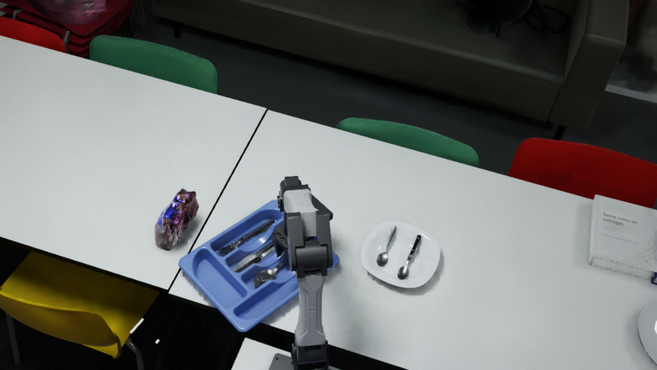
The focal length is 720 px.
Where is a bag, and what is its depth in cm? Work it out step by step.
Location: (181, 214)
Opposite edges: (157, 246), (192, 191)
Size in the image = √((192 - 157)² + (246 - 191)²) = 65 px
True size ≈ 18.3 cm
Depth = focal length × true size / size in the image = 720 × 18.3 / 65 = 202.7 cm
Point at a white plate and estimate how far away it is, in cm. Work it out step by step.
Location: (417, 264)
Opposite edges: (366, 237), (434, 271)
Size in the image = √((434 - 366)² + (271 - 237)²) = 76 px
True size ≈ 21.3 cm
Depth = focal length × true size / size in the image = 720 × 21.3 / 76 = 201.8 cm
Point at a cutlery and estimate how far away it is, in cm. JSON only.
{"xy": [271, 273], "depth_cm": 196.1}
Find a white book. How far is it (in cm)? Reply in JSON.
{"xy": [612, 227], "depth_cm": 211.4}
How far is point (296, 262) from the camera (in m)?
1.55
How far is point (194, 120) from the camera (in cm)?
233.1
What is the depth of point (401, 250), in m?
2.05
